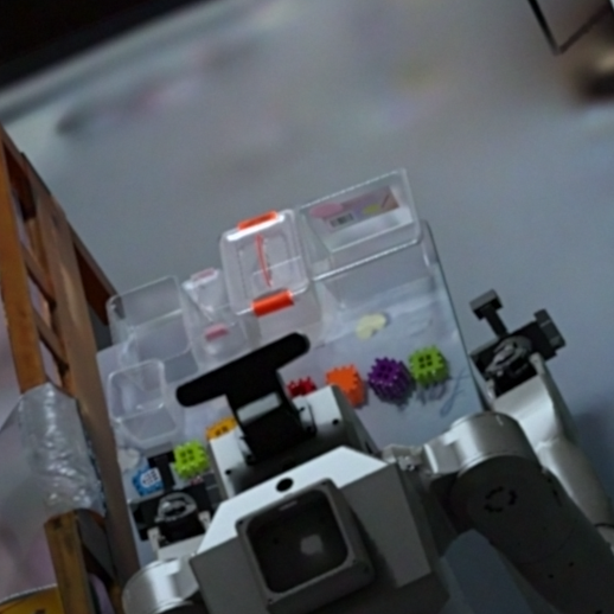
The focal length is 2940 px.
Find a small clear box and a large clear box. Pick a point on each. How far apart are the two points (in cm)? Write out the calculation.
Small clear box: pixel (153, 410), depth ≈ 473.3 cm
Large clear box: pixel (337, 244), depth ≈ 493.0 cm
Offset in the image plane ≈ 38.7 cm
Depth offset = 493.0 - 473.3 = 19.7 cm
Distance = sqrt(offset in the image plane^2 + depth offset^2) = sqrt(38.7^2 + 19.7^2) = 43.4 cm
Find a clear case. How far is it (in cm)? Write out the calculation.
Pixel: (273, 292)
Edge pixels: (226, 290), (304, 266)
Size in the image = sqrt((304 - 226)^2 + (290 - 266)^2) = 82 px
Real size ≈ 13.6 cm
Depth = focal length * real size / size in the image = 2940 * 13.6 / 82 = 487.6 cm
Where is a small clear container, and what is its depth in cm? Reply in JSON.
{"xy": [228, 336], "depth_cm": 482.8}
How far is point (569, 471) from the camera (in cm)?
410.5
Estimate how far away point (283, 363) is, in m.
3.60
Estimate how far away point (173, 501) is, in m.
4.30
